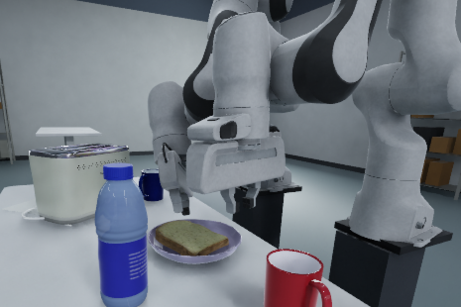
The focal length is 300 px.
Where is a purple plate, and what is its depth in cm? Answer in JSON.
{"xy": [232, 235], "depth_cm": 66.1}
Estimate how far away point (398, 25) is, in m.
0.59
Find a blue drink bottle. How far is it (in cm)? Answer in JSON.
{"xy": [116, 225], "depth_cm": 39.3}
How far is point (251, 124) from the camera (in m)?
0.43
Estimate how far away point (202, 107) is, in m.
0.56
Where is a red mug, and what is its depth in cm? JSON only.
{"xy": [293, 296], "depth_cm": 36.7}
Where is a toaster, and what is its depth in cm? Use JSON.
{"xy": [76, 170], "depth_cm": 72.3}
